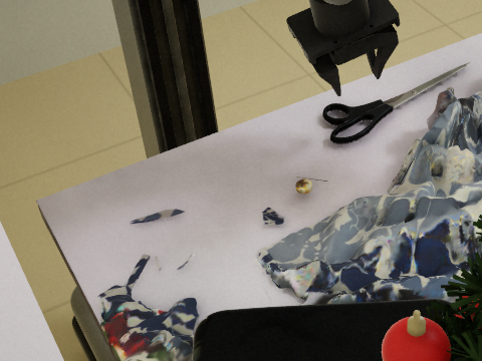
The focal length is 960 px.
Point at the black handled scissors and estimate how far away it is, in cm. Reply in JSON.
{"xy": [356, 113], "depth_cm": 111.5}
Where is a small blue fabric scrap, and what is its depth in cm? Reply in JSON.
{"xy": [278, 220], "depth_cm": 99.7}
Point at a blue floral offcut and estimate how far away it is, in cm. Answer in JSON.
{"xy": [135, 317], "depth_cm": 88.7}
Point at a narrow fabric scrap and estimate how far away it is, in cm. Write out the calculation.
Location: (156, 217)
Endpoints: (129, 223), (180, 210)
Span in the image = √((180 − 129)² + (223 − 210)²) = 53 px
Physical span ≈ 5.5 cm
Distance from the camera = focal length × physical span / span in the image = 960 × 5.5 / 53 = 99.6 cm
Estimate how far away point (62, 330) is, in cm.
195.9
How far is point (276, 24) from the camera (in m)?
2.81
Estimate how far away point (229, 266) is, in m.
0.95
